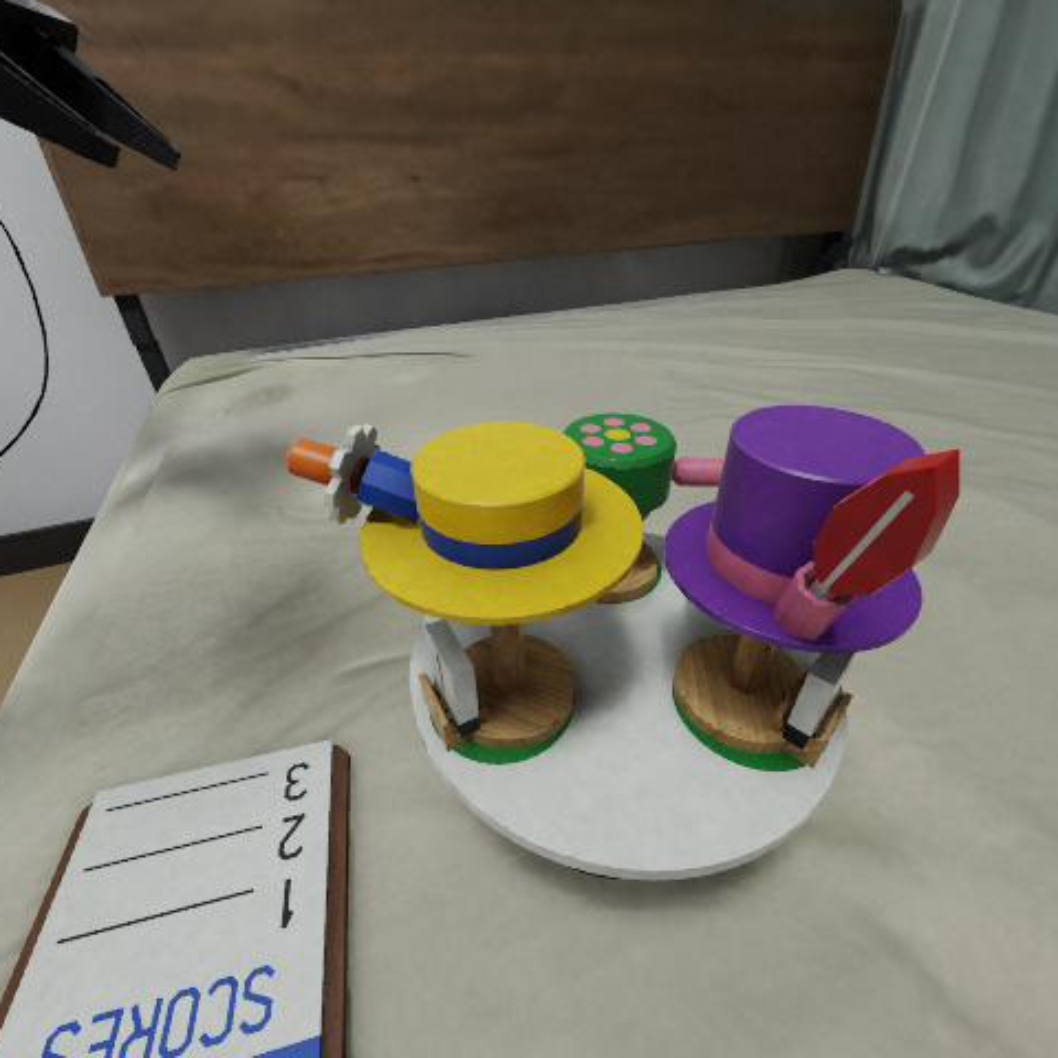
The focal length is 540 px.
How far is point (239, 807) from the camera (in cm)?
25.6
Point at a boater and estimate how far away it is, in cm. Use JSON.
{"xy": [424, 530], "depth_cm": 15.8}
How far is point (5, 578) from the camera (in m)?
1.076
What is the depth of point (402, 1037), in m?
0.195
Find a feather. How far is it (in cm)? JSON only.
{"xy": [851, 547], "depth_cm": 11.5}
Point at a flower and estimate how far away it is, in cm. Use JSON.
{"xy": [311, 466], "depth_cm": 16.4}
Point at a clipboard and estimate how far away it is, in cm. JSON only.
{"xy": [338, 915], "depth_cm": 22.1}
